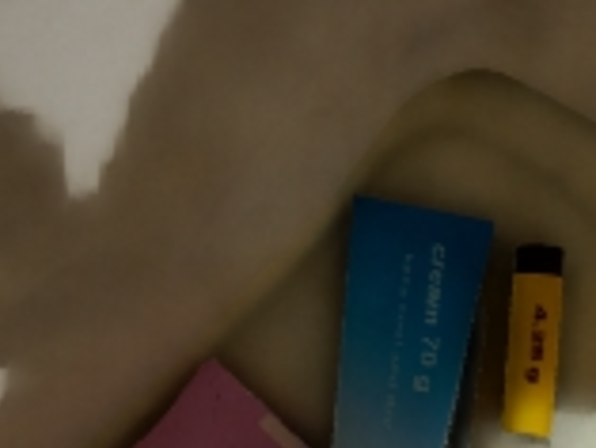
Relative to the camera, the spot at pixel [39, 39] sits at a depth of 164 mm.
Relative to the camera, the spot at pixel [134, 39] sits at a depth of 183 mm.
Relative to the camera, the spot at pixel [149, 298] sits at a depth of 271 mm.
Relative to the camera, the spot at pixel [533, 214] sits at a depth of 343 mm.
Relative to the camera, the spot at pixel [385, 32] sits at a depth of 259 mm.
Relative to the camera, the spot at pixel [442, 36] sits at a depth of 293 mm.
